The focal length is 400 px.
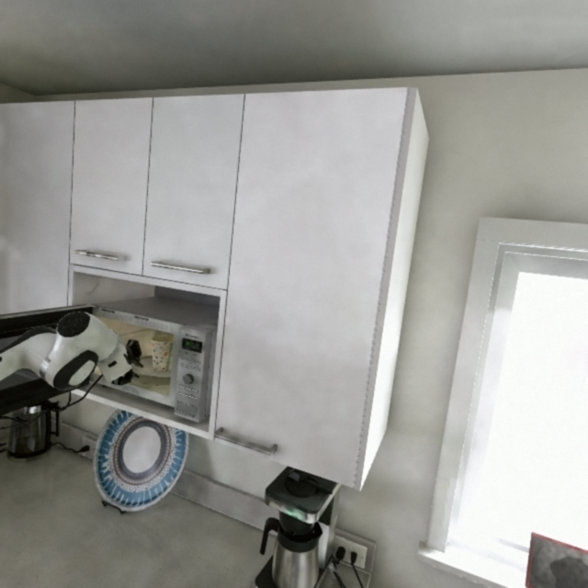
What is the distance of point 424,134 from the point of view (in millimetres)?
1056

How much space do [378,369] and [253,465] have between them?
81.3 centimetres

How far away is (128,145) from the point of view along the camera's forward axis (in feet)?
3.73

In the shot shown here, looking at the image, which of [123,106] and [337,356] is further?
[123,106]

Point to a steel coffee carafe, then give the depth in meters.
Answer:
(288, 566), 1.161 meters

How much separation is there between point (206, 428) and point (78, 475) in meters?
0.94

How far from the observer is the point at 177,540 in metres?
1.38

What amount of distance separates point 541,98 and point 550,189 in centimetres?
24.3

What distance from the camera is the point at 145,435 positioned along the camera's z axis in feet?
5.27

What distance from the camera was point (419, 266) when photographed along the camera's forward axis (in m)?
1.22

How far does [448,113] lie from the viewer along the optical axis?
1157mm

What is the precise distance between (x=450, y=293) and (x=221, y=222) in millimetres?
696

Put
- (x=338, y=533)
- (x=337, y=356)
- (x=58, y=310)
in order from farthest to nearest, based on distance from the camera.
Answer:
(x=338, y=533), (x=58, y=310), (x=337, y=356)

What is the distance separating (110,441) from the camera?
1.64 m

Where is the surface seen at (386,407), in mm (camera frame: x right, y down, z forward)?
(277, 341, 1200)

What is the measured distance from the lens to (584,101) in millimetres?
1033

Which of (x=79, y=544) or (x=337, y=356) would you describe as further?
(x=79, y=544)

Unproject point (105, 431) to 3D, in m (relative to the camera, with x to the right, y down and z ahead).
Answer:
(-0.784, 0.571, 1.660)

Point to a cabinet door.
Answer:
(311, 170)
